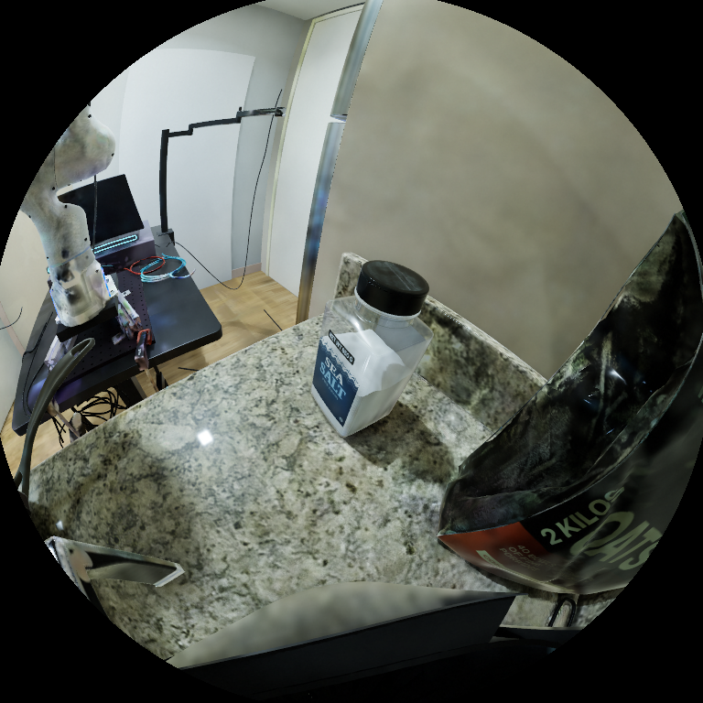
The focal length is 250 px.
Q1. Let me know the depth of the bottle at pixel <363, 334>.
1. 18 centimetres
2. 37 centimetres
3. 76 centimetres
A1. 1

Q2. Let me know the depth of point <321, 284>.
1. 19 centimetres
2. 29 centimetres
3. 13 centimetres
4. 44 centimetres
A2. 4

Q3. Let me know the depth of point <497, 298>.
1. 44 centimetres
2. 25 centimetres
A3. 2

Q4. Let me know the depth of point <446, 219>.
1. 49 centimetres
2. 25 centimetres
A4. 2

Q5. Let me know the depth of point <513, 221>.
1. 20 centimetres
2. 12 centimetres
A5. 1

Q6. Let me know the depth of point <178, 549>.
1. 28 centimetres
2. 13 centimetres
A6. 2

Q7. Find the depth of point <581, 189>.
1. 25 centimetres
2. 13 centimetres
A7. 2

